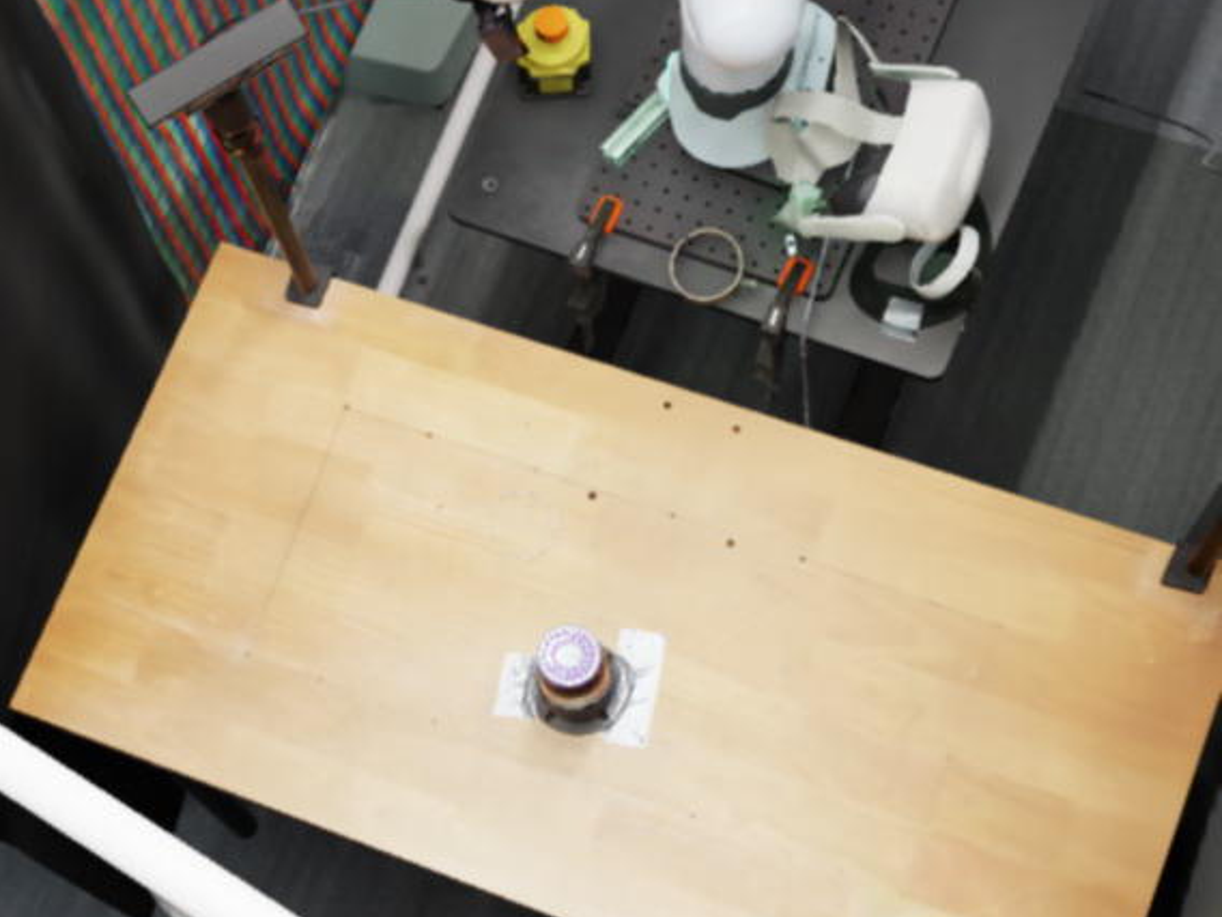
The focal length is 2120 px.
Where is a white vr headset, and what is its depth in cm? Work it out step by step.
Position in the image: (876, 203)
Endpoints: (773, 103), (972, 198)
Apparent size = √((972 − 773)² + (198 − 103)²) = 221 px
Physical size ≈ 23.8 cm
Depth = focal length × physical size / apparent size = 2120 × 23.8 / 221 = 228.3 cm
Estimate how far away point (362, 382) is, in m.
2.394
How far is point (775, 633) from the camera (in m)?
2.242
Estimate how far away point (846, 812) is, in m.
2.177
